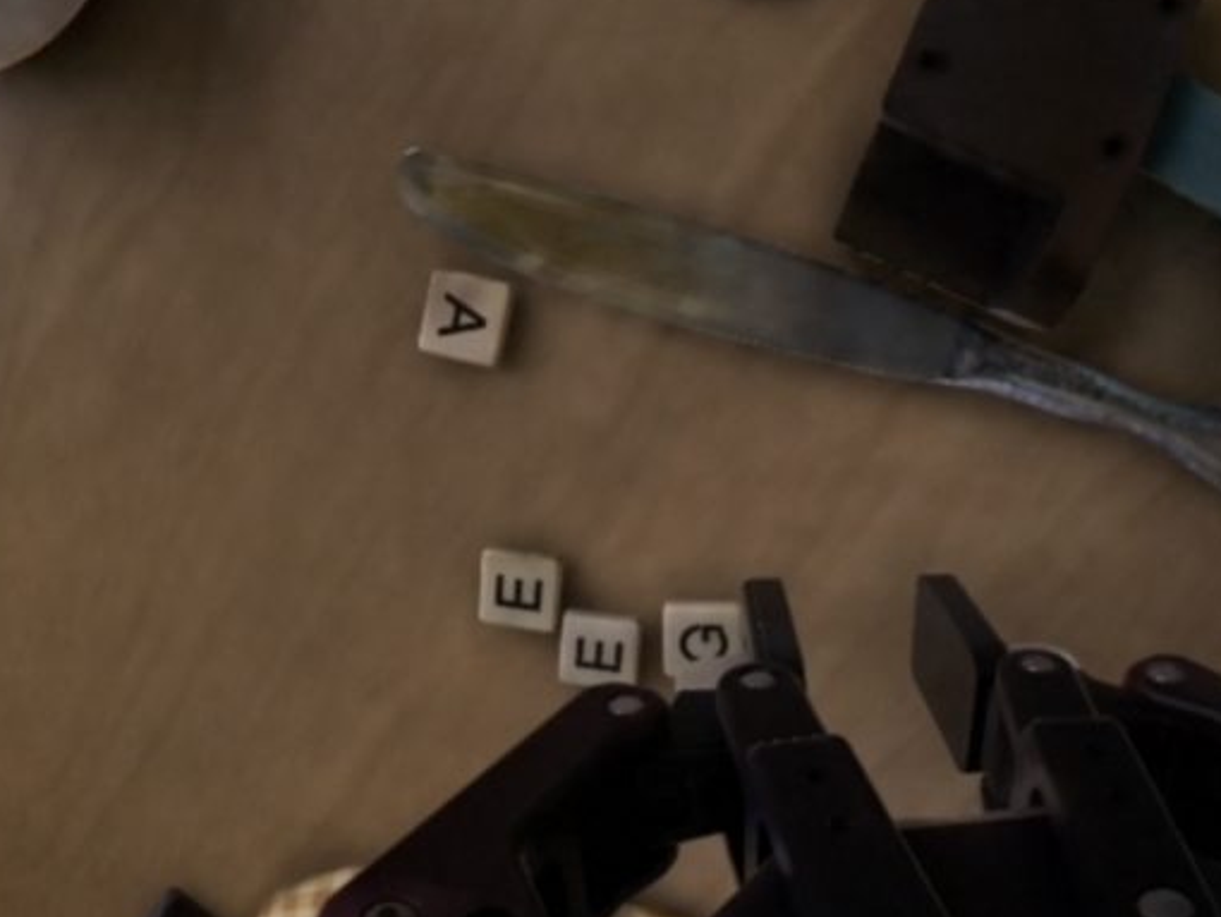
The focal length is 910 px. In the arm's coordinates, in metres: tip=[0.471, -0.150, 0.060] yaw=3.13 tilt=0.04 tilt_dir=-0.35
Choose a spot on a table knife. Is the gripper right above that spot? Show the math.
Table knife: at (827, 312)
Spot straight below the gripper: (824, 548)
Offset right in the image ≈ -0.001 m
Offset up in the image ≈ 0.055 m
Image right, in the arm's axes = (cos(yaw), sin(yaw)) = (cos(3.13), sin(3.13)) = (-1.000, 0.012)
Image up, in the arm's axes = (-sin(yaw), cos(yaw)) = (-0.012, -1.000)
Move = offset right × image right + offset up × image up = -0.001 × (-1.000, 0.012) + 0.055 × (-0.012, -1.000) = (0.000, -0.055) m
Target = tip + move = (0.471, -0.150) + (0.000, -0.055) = (0.471, -0.205) m
Distance to move = √(0.000² + (-0.055)²) = 0.055 m
Lined up (within 0.02 m)? 0.055 ≥ 0.02, so no
